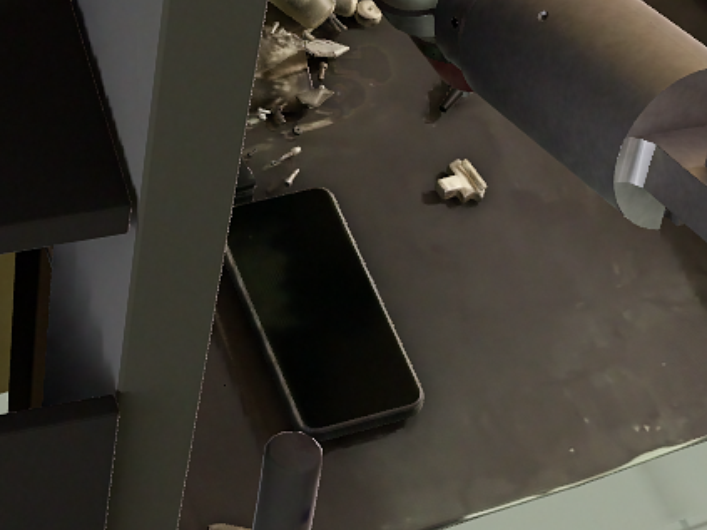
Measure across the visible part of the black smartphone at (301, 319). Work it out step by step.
Physical size: about 8.1 cm
Endpoints: (256, 339), (376, 288)
Size in the image = sqrt((376 - 256)^2 + (339 - 288)^2) = 130 px
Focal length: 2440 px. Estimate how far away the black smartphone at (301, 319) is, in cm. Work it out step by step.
Depth = focal length * physical size / size in the image = 2440 * 8.1 / 130 = 152.0 cm
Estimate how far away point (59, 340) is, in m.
1.223
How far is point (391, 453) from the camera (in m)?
1.424
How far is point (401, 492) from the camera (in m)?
1.409
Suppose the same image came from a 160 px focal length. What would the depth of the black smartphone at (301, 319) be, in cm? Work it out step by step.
Depth = focal length * physical size / size in the image = 160 * 8.1 / 130 = 10.0 cm
